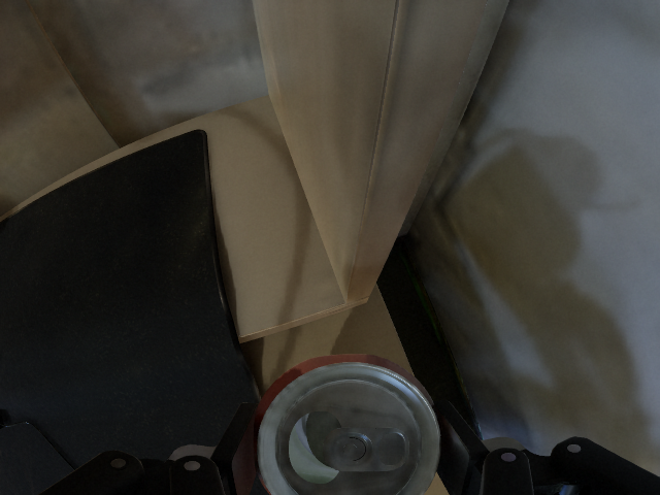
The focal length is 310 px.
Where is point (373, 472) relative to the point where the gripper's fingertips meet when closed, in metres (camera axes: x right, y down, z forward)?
(0.007, 0.001, -0.030)

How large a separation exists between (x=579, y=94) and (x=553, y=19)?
105 mm

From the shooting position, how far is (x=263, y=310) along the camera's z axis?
0.711ft

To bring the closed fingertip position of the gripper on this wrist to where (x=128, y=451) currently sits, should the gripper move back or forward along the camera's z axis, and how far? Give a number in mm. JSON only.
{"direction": "forward", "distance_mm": 78}

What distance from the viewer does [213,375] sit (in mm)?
204

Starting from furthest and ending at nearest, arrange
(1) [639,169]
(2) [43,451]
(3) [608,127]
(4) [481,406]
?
(4) [481,406]
(3) [608,127]
(1) [639,169]
(2) [43,451]

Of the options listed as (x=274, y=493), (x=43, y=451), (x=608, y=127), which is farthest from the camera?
(x=608, y=127)

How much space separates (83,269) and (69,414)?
13.9 cm

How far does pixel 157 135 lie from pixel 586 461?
15.51 inches

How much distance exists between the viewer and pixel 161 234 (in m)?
0.236

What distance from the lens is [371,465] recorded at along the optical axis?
0.074m

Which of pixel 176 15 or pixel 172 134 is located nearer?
pixel 176 15

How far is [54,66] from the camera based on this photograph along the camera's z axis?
0.166 m

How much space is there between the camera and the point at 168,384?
19.9 cm

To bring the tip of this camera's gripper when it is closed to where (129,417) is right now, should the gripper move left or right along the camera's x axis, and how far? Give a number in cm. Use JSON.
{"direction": "left", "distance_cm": 17.2}

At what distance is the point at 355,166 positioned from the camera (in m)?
0.093

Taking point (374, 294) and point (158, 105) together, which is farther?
point (158, 105)

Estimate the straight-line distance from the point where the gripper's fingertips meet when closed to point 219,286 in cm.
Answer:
14.5

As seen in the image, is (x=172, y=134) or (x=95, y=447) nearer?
(x=95, y=447)

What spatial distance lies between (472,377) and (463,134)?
682 mm

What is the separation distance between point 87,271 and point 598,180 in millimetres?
582

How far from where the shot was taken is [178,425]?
0.195 m

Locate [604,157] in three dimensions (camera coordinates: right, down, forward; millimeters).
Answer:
(341, -112, 266)

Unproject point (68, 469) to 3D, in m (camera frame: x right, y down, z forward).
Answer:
(-0.251, 0.213, 0.165)

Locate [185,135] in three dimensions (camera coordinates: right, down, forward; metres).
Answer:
(-0.151, -0.117, 0.285)

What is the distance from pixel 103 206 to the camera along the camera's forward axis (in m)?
0.251

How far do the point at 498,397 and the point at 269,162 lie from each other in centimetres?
80.3
